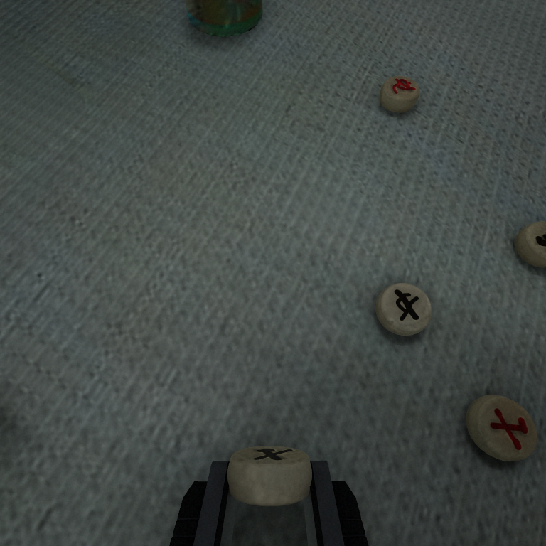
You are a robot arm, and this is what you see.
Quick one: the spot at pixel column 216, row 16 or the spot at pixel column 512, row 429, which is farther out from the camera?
The spot at pixel column 216, row 16
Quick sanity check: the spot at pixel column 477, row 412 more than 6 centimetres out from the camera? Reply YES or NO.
YES
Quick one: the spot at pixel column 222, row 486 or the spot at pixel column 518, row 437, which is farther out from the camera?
The spot at pixel column 518, row 437
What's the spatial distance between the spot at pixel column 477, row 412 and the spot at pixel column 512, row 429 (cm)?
Roughly 1.4 centimetres
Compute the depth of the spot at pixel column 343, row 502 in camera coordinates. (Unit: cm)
Roughly 8.9 centimetres
